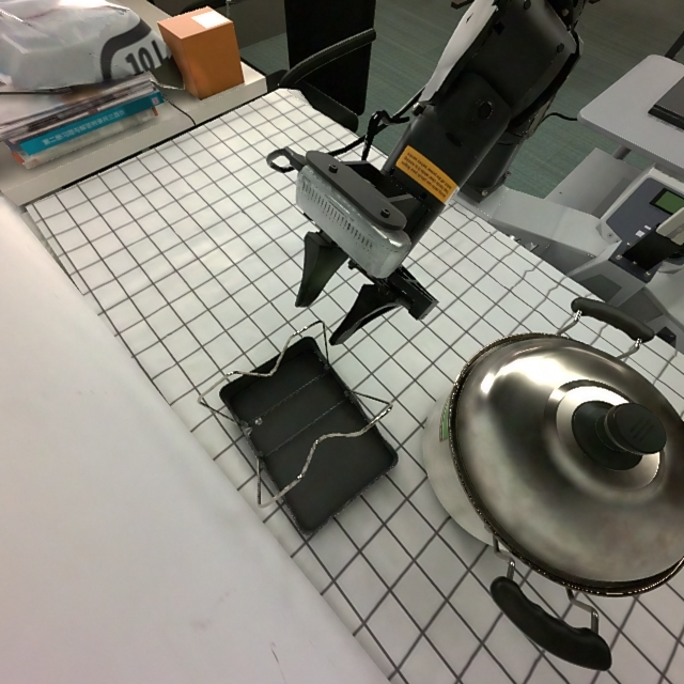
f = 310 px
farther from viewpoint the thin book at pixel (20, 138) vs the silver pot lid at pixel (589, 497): the thin book
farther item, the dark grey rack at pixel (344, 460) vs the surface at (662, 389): the surface at (662, 389)
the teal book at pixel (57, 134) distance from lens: 55.5cm
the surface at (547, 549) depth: 23.1cm
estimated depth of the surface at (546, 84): 18.2cm
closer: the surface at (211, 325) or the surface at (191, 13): the surface at (211, 325)
